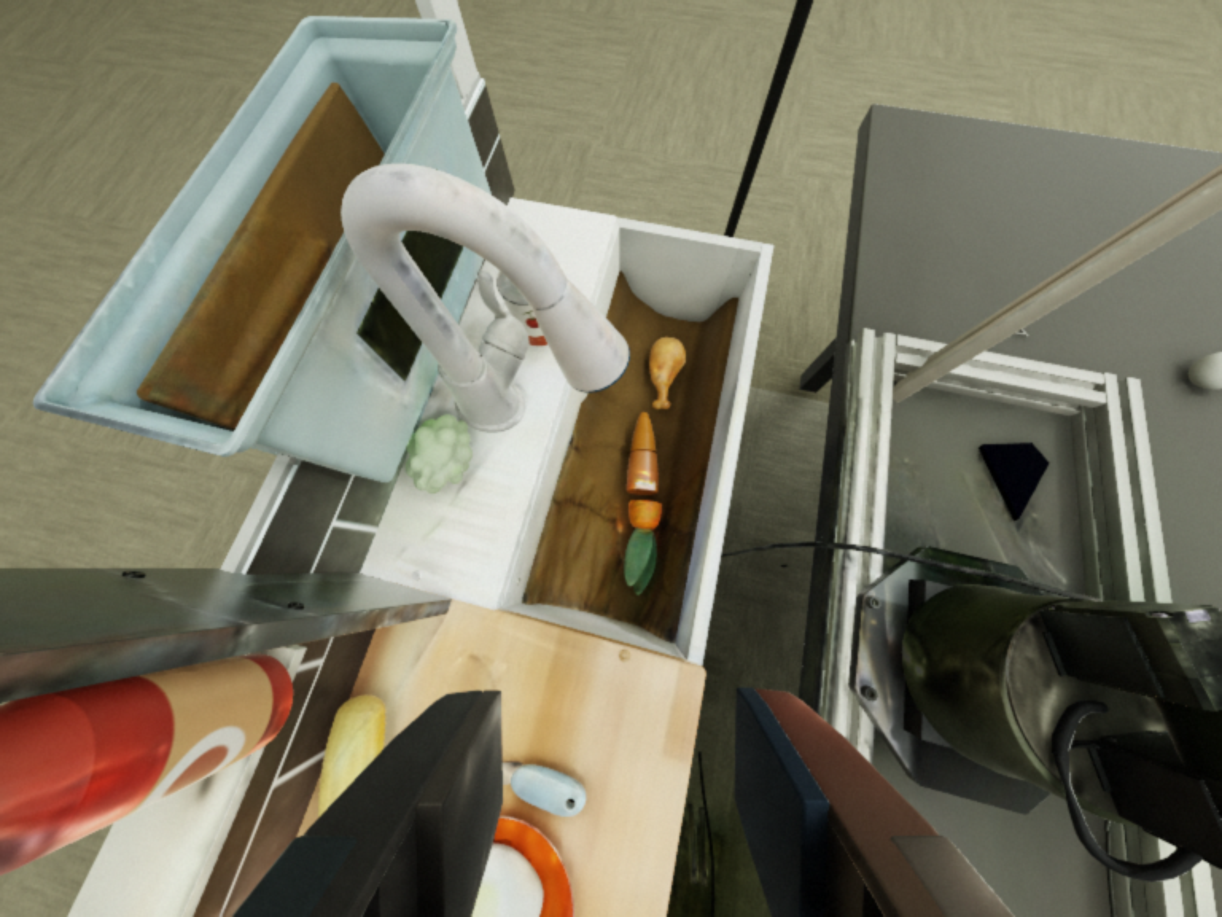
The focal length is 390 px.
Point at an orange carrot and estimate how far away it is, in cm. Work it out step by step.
Position in the image: (643, 567)
Endpoints: (638, 595), (645, 500)
Size in pixels = sqrt((645 - 638)^2 + (595 - 500)^2) = 95 px
Physical size ≈ 9.6 cm
Distance from the camera = focal length * physical size / size in pixels = 390 * 9.6 / 95 = 39.4 cm
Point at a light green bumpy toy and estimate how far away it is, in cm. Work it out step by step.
Position in the image: (449, 444)
Endpoints: (439, 417), (439, 491)
Size in pixels = 491 - 417 = 74 px
Physical size ≈ 5.6 cm
Distance from the camera = focal length * physical size / size in pixels = 390 * 5.6 / 74 = 29.5 cm
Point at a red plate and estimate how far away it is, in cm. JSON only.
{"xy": [540, 847], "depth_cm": 24.0}
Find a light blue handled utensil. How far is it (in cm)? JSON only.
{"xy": [529, 788], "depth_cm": 24.7}
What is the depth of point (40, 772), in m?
0.09
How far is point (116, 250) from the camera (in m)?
1.10
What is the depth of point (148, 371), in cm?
18.4
